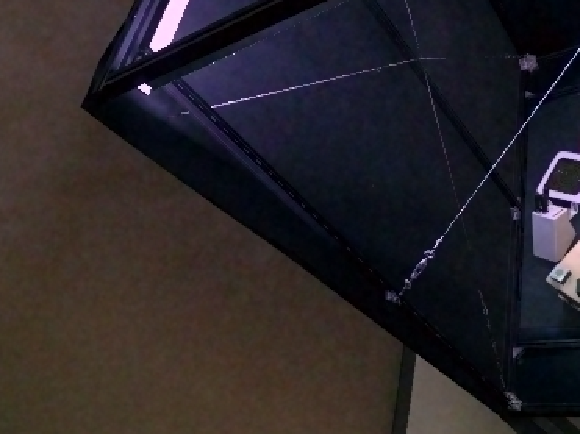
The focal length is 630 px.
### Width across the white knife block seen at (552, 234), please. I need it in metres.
0.12m

